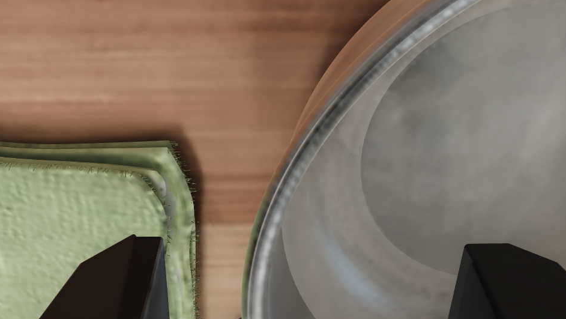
**How far away from the viewer does point (509, 43) sit? Use mm. Number only.**
117

**Distance between point (324, 237) and point (553, 249) please
Use mm. Number only.**
56

**Judging from the image, how far is point (54, 226) from point (509, 43)? Use mm. Number only.**
100

**Tell me how far into the scene point (375, 202) sits, measured from the camera. Use mm. Number only.**
136

**Point (54, 226) — depth? Use mm. Number only.**
126

**Estimate the distance between the camera and point (324, 237). Use mm. Number only.**
135

**How much distance lies between point (517, 47) and point (553, 116), point to point? Use mm. Number only.**
19

